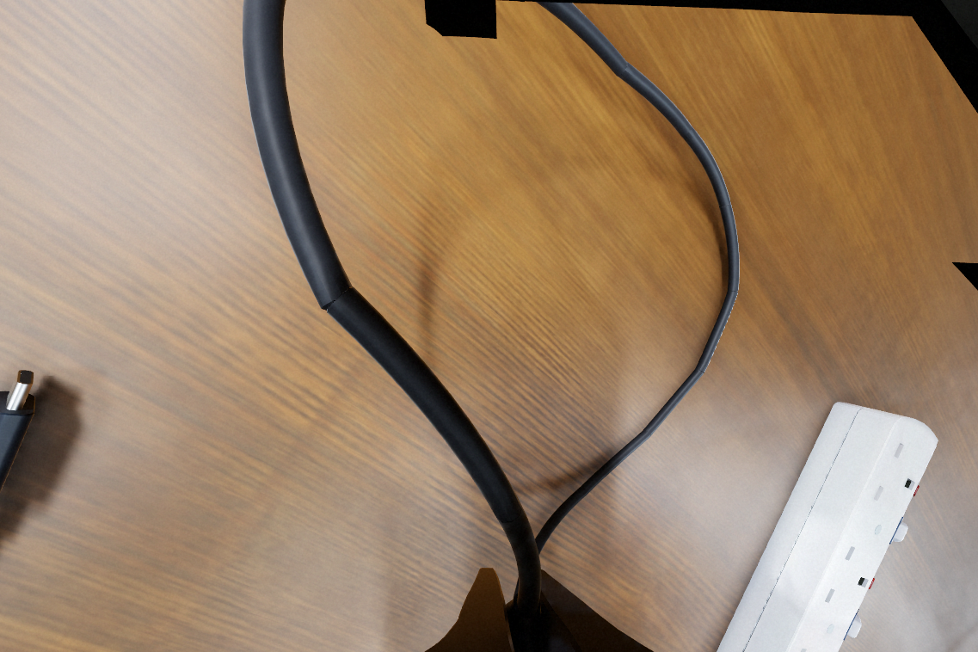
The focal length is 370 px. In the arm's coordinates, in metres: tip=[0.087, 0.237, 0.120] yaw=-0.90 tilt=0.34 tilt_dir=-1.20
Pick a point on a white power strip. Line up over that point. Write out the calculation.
White power strip: at (805, 607)
Where the gripper would land: (454, 490)
Gap right in the image: about 0.163 m
Gap up in the image: about -0.077 m
Image right, in the arm's axes = (cos(yaw), sin(yaw)) = (cos(-0.90), sin(-0.90)) = (0.622, -0.783)
Image up, in the arm's axes = (-sin(yaw), cos(yaw)) = (0.783, 0.622)
Move = gap right * image right + gap up * image up = 0.163 * (0.622, -0.783) + (-0.077) * (0.783, 0.622) = (0.041, -0.176) m
New position = tip + move = (0.087, 0.237) + (0.041, -0.176) = (0.128, 0.061) m
Length of the move = sqrt(0.041^2 + (-0.176)^2) = 0.181 m
Lined up already (within 0.02 m)? 0.181 >= 0.02, so no
